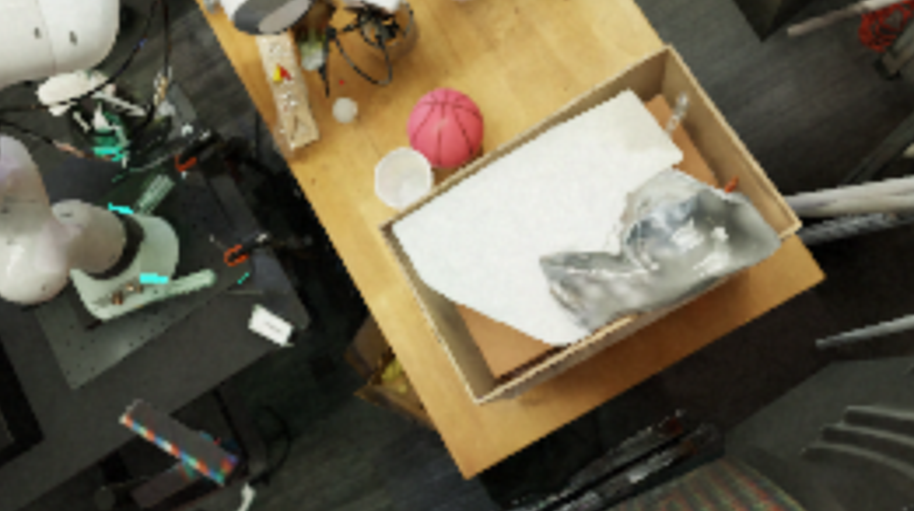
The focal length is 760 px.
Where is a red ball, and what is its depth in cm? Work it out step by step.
Pixel: (449, 127)
Edge pixels: (420, 101), (472, 153)
Apparent span = sqrt((472 - 420)^2 + (153 - 101)^2) = 74 px
True span ≈ 10.8 cm
Distance = focal length * true span / apparent span = 760 * 10.8 / 74 = 110.9 cm
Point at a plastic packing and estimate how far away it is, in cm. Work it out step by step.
Pixel: (611, 257)
Edge pixels: (452, 297), (710, 168)
Apparent span = sqrt((710 - 452)^2 + (297 - 168)^2) = 288 px
True span ≈ 34.1 cm
Distance = focal length * true span / apparent span = 760 * 34.1 / 288 = 90.0 cm
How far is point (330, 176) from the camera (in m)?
1.276
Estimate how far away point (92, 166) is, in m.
1.538
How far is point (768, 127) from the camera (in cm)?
186.4
